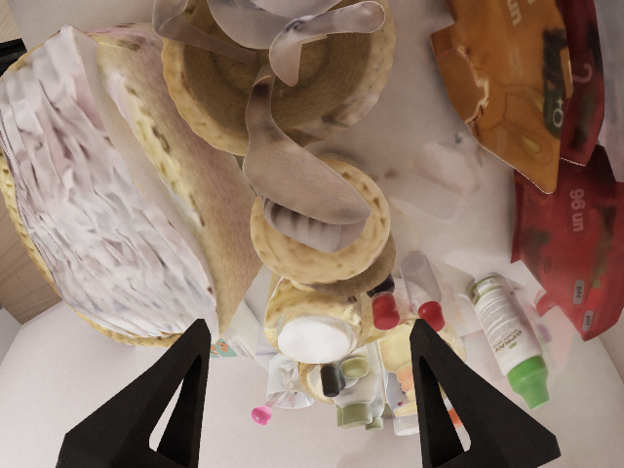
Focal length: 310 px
**Question:** how far between the translucent plastic utensil near (292, 36) and the orange snack bag near (505, 85)
In mm, please. Number only.
**Answer:** 147

**Question:** Estimate the camera's range to the orange snack bag near (505, 85). In mm, please. Number only.
**Answer:** 145

**Question:** If I'm looking through this camera, how far away is the translucent plastic utensil near (292, 36) in mm? Number only.
**Answer:** 75

**Question:** how far away is pixel (31, 107) from pixel (204, 230)
In mm, please. Number only.
**Answer:** 118

**Question:** Find how much deeper pixel (212, 258) is than pixel (144, 169) in this image. In mm, please. Number only.
**Answer:** 33

**Question:** Pixel (468, 412) is how far from the camera in mm? Number only.
**Answer:** 70

